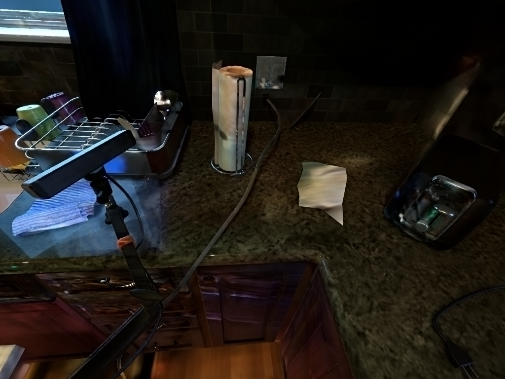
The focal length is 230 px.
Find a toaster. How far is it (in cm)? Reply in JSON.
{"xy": [454, 206], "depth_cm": 47.2}
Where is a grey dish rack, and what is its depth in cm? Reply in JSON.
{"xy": [79, 140], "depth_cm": 75.7}
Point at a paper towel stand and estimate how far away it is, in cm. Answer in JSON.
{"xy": [235, 174], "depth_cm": 70.9}
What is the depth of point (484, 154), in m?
0.555
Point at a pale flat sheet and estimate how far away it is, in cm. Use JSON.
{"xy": [327, 192], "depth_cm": 66.1}
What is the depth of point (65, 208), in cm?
52.9
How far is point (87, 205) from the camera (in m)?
0.542
